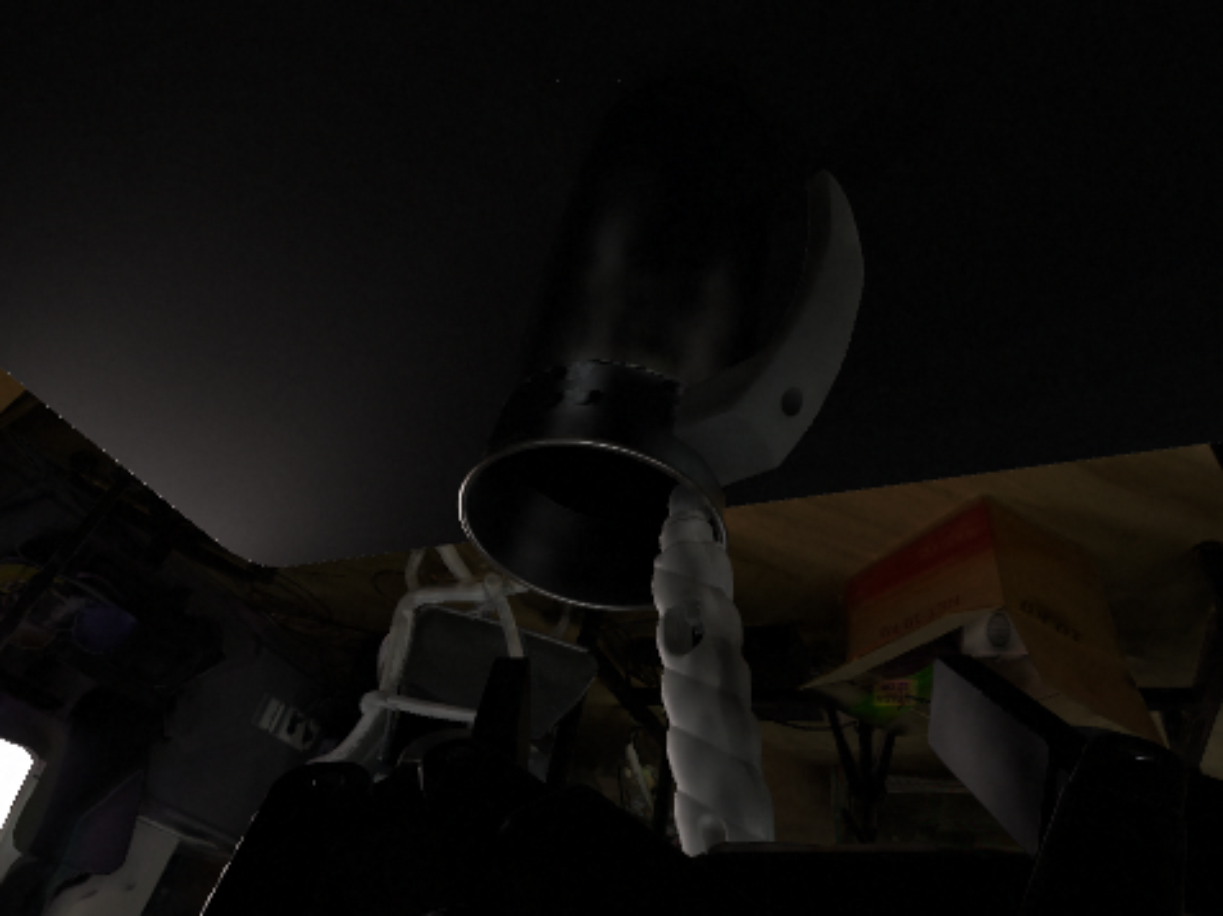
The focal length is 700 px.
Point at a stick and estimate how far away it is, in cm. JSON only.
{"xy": [714, 799], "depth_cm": 14.5}
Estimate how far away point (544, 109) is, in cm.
34.2
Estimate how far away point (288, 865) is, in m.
0.08
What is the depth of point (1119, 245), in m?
0.33
